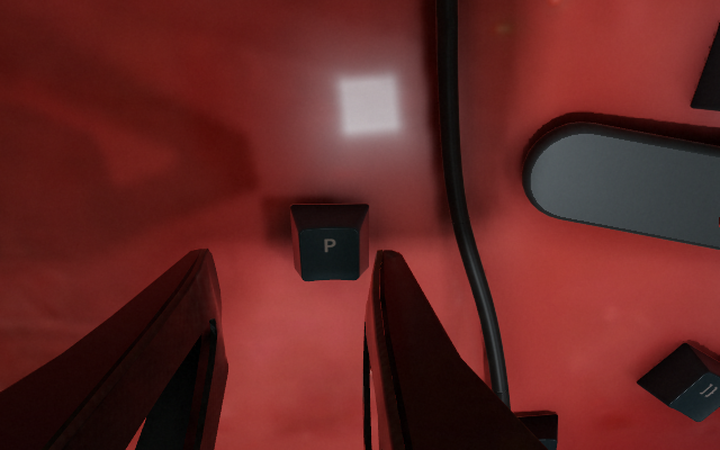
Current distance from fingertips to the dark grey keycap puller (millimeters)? ~75 mm
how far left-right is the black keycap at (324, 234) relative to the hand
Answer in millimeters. right: 4 mm
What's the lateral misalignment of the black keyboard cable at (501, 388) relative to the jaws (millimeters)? right: 47 mm
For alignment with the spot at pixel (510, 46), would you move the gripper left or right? right
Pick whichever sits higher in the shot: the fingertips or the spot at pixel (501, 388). the fingertips
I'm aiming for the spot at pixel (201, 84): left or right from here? left
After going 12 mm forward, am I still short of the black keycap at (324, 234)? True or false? true
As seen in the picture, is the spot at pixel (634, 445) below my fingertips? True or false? true
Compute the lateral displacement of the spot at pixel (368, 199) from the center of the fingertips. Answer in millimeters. right: 14 mm
